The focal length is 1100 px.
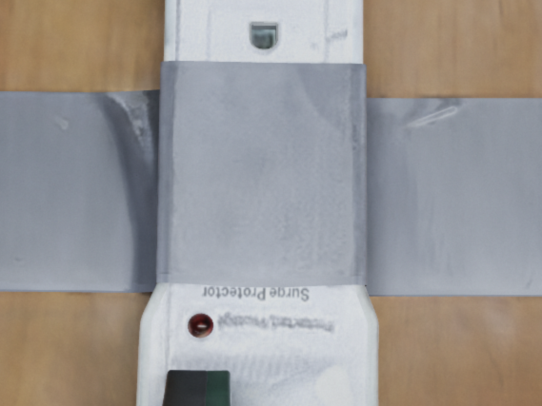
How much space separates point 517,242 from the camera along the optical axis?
0.258 metres

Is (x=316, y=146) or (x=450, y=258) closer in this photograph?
(x=316, y=146)

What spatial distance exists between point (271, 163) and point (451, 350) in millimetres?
64

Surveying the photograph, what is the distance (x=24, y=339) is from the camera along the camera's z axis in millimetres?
253

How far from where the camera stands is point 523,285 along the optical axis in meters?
0.256

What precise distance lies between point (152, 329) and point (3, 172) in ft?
0.196

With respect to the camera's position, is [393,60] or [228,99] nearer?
[228,99]

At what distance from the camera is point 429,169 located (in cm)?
26.0

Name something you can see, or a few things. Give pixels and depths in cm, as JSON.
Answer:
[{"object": "duct tape", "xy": [211, 137], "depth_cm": 23.2}]

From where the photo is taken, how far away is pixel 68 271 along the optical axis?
25.4 centimetres

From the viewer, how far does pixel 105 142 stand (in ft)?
0.850

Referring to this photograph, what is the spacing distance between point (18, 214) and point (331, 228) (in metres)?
0.076

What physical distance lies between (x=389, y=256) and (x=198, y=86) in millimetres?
61

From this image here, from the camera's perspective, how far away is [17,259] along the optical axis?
10.01 inches

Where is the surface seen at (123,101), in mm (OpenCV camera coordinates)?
(-35, -24, 259)

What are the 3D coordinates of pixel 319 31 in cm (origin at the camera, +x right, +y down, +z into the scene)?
(1.0, -3.7, 23.7)

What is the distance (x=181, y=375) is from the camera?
184 millimetres
